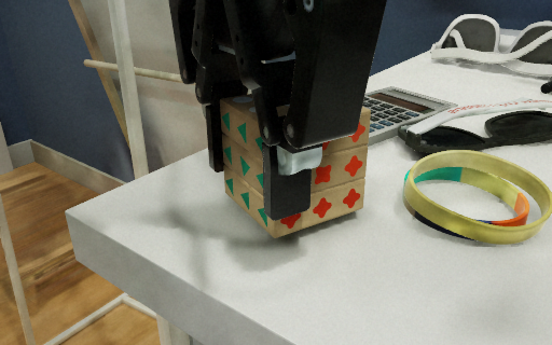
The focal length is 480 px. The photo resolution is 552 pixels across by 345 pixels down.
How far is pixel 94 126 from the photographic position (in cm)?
171.9

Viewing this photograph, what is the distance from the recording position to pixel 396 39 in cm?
90.4

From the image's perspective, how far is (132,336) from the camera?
1.18 meters

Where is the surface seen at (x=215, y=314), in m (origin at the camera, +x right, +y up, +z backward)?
(-0.026, -0.061, -0.205)

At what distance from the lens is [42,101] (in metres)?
1.90

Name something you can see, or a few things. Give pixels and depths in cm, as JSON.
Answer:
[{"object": "folded sunglasses", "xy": [428, 136], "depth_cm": 34.5}, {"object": "yellow wristband", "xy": [429, 162], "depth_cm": 26.6}, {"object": "white sunglasses", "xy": [480, 31], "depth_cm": 55.5}]

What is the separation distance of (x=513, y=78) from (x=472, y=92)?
7.9 centimetres

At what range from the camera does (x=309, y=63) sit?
0.522ft

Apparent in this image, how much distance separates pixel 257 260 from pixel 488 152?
0.654 ft

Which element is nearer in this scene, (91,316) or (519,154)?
(519,154)

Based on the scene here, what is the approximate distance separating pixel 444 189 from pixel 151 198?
17.4 cm

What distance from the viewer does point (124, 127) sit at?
124.4 cm

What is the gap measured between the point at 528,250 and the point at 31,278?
1.46 meters

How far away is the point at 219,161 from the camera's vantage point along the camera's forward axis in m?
0.26

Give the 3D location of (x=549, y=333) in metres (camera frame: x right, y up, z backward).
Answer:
(0.104, -0.061, -0.181)

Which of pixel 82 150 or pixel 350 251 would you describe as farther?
pixel 82 150

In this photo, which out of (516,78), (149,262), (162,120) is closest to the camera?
(149,262)

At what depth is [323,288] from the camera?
0.20 m
